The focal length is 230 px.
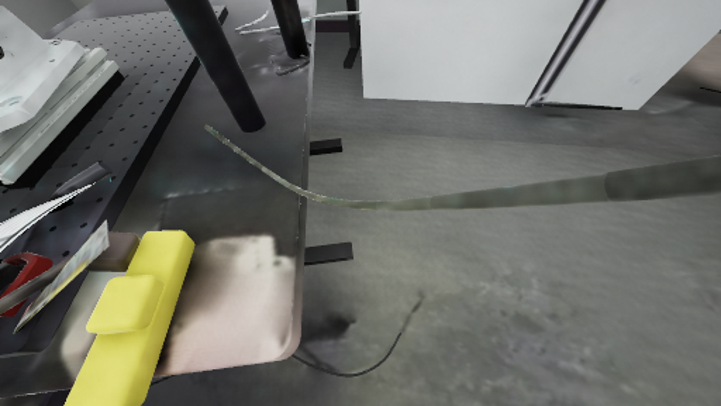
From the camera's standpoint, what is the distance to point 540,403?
0.689m

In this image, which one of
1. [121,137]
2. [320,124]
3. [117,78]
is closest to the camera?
[121,137]

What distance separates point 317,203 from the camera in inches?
45.08

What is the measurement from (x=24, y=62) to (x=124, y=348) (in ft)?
1.049

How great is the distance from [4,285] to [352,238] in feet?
2.959

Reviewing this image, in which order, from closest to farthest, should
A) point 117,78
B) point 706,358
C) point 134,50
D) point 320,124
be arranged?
point 117,78, point 134,50, point 706,358, point 320,124

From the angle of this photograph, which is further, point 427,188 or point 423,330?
point 427,188

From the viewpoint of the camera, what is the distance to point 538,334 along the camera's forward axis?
0.786 metres

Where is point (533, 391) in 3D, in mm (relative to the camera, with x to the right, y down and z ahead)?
(535, 583, 706)

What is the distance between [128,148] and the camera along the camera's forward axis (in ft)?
0.792

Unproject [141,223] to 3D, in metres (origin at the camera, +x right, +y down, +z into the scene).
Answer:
(-0.197, 0.018, 0.204)

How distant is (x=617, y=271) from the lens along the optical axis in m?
0.887

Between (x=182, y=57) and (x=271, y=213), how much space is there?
0.341 meters

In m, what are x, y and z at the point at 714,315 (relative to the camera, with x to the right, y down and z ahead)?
(1.230, 0.389, 0.790)

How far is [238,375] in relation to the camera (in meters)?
0.769

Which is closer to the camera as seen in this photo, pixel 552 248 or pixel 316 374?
pixel 316 374

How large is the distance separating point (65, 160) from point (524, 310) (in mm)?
1167

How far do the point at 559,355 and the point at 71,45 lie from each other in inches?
51.22

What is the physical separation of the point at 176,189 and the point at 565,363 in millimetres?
1126

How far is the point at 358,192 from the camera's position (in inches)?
46.07

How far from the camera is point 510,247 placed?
96.4 centimetres

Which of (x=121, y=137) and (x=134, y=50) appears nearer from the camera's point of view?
(x=121, y=137)

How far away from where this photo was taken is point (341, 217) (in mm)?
1092
